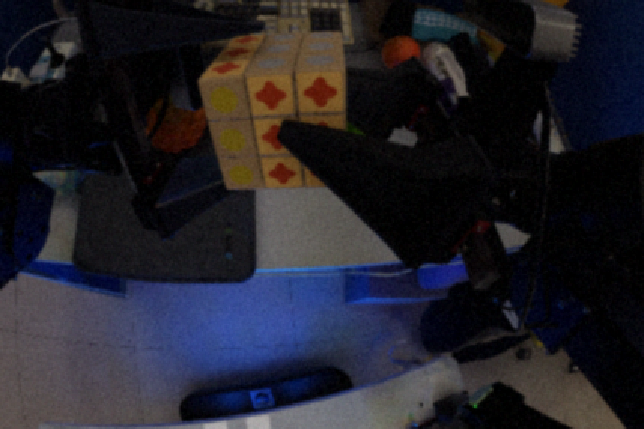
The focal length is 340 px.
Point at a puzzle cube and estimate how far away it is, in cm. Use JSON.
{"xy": [265, 69], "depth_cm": 12.1}
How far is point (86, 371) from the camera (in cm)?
83.2
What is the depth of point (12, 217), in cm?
14.0
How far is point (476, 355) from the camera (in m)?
1.021
